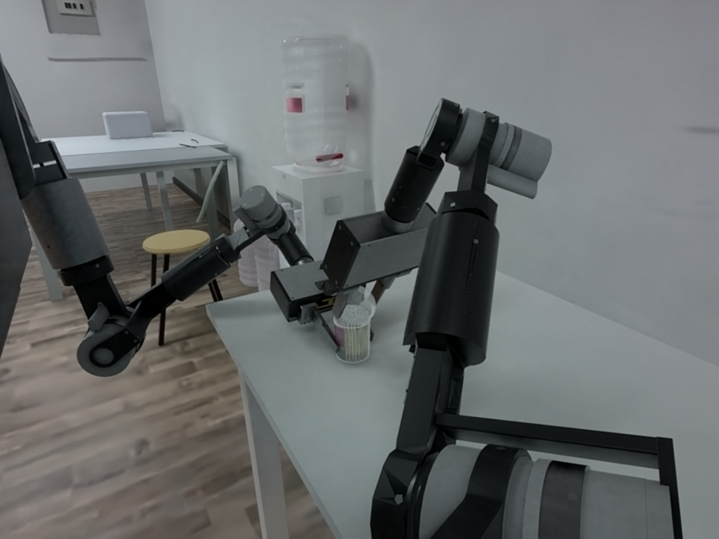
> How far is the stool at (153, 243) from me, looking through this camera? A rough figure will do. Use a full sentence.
Measured from the camera, the stool at (153, 243) is 208 cm away.
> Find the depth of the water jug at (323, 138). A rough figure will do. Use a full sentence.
Measured from the camera, the water jug at (323, 138) is 167 cm away.
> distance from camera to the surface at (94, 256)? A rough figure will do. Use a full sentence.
From the viewpoint of this photo, the surface at (94, 256) is 69 cm away.
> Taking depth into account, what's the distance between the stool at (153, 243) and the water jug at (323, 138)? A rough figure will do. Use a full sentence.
Measured in 3D, the distance from the stool at (153, 243) to the water jug at (323, 138) is 101 cm.
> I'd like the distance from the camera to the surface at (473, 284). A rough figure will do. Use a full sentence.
In camera coordinates, the surface at (473, 284) has a depth of 32 cm.
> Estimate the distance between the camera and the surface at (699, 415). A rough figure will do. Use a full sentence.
In camera coordinates, the surface at (699, 415) has a depth of 55 cm.
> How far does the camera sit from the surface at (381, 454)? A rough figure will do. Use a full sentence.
The picture puts the surface at (381, 454) at a depth of 50 cm.
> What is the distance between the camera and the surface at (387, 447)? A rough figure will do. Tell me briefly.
The depth at the surface at (387, 447) is 51 cm.
